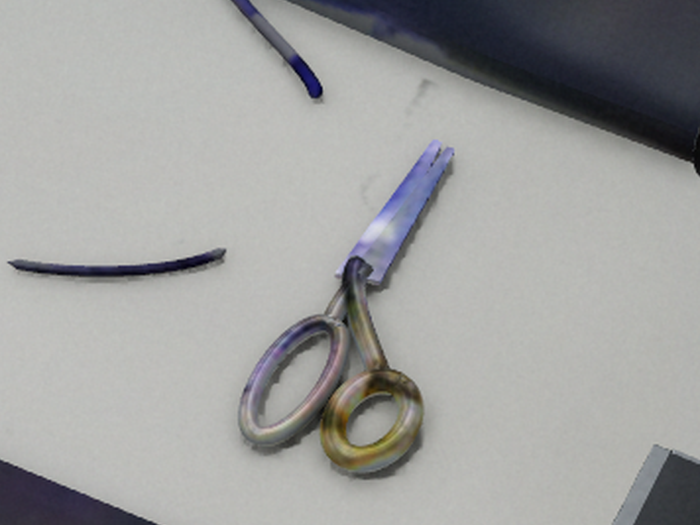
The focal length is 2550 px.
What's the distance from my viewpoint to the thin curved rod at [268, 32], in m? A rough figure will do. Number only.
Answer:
1.3
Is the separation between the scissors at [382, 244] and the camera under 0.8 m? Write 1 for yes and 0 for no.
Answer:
0
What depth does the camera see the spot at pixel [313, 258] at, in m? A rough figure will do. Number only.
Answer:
1.2
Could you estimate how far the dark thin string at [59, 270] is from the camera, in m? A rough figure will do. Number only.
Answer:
1.2
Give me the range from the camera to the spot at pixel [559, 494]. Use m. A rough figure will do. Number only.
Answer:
1.1
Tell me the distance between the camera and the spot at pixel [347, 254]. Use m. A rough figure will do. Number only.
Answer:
1.2
